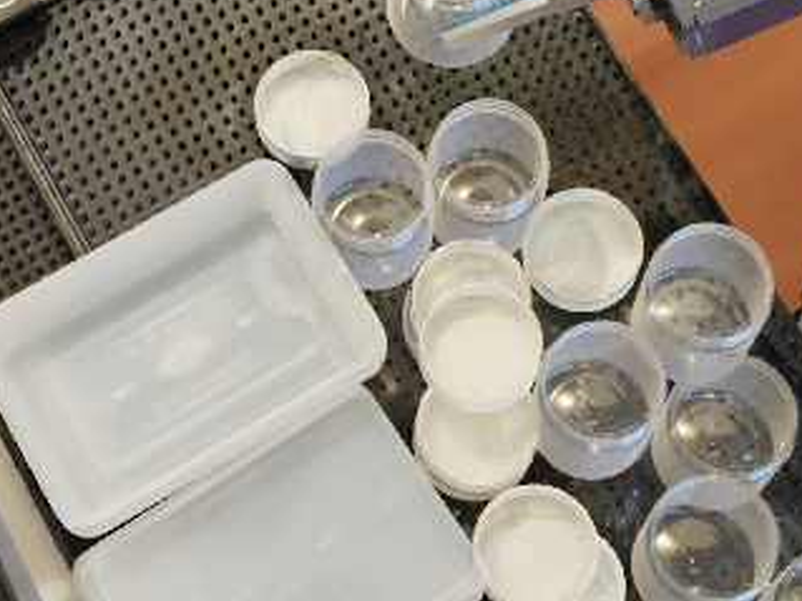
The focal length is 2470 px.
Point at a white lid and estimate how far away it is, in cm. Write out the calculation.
Position in the image: (599, 260)
Endpoints: (555, 306), (610, 196)
Apparent size = sqrt((610 - 555)^2 + (306 - 196)^2) = 123 px
Actual size ≈ 6.4 cm
Depth = focal length * actual size / apparent size = 2470 * 6.4 / 123 = 128.5 cm
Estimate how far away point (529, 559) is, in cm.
121.2
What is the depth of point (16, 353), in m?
1.26
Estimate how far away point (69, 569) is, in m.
1.24
